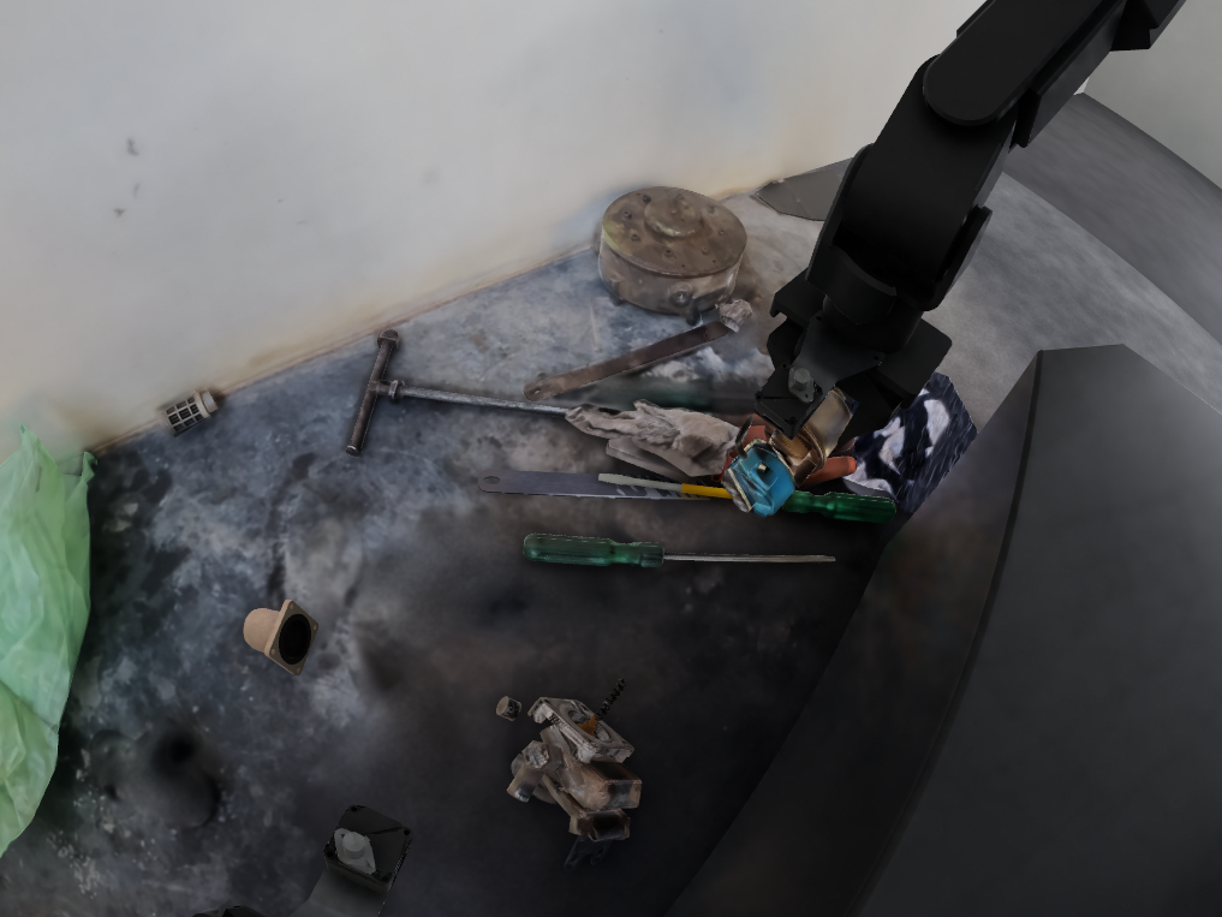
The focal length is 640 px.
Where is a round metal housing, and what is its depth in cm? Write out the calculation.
Pixel: (689, 269)
Edges: (602, 226), (736, 275)
Apparent size = √((736 − 602)² + (275 − 226)²) = 143 px
Actual size ≈ 14.6 cm
Distance = focal length × actual size ÷ apparent size = 640 × 14.6 ÷ 143 = 65.3 cm
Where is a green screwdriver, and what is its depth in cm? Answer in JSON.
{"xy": [832, 504], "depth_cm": 46.8}
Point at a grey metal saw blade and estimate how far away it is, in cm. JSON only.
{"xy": [554, 480], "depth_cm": 50.0}
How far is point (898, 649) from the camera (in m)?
0.24
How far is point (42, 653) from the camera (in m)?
0.31
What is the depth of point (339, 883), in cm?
17.1
